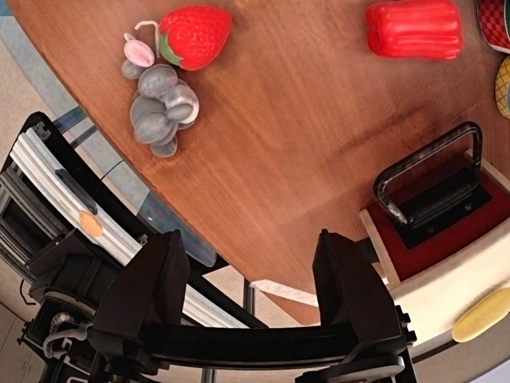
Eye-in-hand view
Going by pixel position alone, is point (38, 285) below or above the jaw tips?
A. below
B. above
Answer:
A
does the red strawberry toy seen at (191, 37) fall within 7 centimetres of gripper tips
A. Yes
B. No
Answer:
B
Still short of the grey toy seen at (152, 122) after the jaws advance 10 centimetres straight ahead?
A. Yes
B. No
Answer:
B
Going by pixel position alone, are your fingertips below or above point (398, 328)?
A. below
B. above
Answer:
B
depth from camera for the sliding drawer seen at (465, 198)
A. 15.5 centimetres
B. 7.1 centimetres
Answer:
A
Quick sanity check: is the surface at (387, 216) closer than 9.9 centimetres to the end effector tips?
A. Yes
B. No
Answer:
B
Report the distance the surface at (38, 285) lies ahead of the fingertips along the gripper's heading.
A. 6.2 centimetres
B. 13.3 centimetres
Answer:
A
